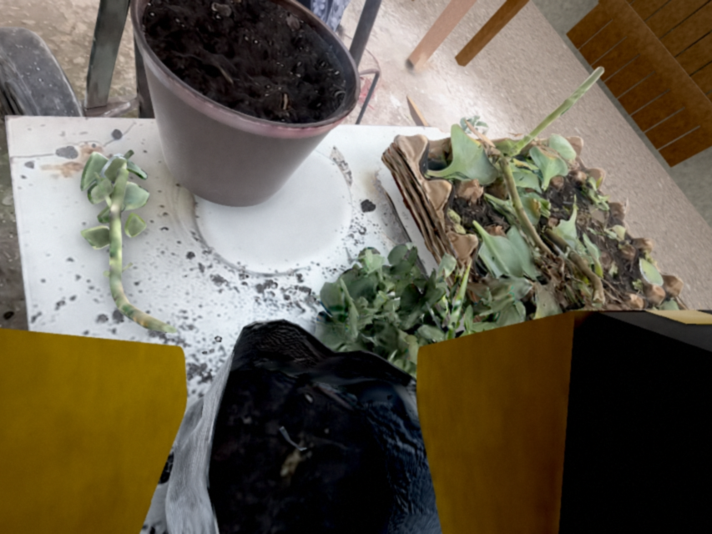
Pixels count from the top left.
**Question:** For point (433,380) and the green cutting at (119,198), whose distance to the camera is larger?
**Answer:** green cutting at (119,198)

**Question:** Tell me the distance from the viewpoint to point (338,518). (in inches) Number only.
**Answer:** 7.5

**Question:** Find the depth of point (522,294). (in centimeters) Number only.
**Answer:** 31.1

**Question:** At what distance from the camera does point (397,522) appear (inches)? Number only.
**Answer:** 7.7

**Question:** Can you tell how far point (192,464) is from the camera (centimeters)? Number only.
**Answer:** 15.4

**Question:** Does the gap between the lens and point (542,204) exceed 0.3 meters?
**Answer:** Yes.

